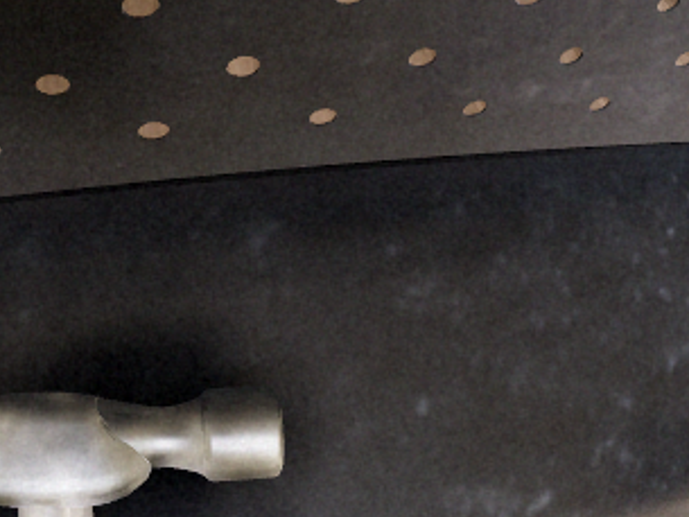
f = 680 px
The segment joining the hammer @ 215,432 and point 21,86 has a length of 5.2 centimetres.
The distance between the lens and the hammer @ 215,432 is 8.7 centimetres.
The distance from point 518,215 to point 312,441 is 5.4 centimetres.
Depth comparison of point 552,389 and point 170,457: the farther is point 552,389.
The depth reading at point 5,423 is 8.1 centimetres.
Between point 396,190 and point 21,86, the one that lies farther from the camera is point 396,190.
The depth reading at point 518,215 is 12.1 centimetres.
